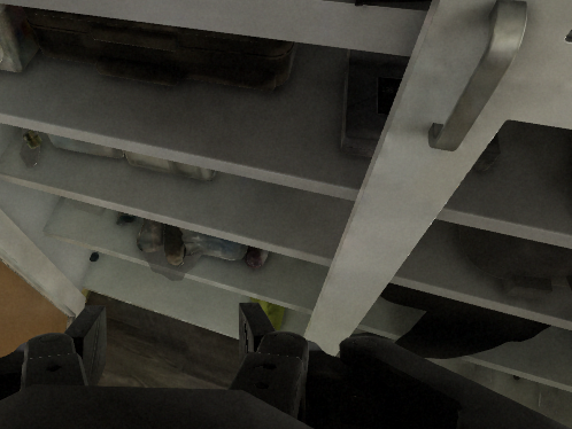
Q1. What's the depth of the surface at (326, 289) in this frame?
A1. 0.652 m

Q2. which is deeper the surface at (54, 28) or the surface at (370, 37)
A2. the surface at (54, 28)

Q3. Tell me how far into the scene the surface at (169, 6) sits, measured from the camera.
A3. 0.303 m

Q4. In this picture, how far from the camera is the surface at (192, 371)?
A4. 1.268 m

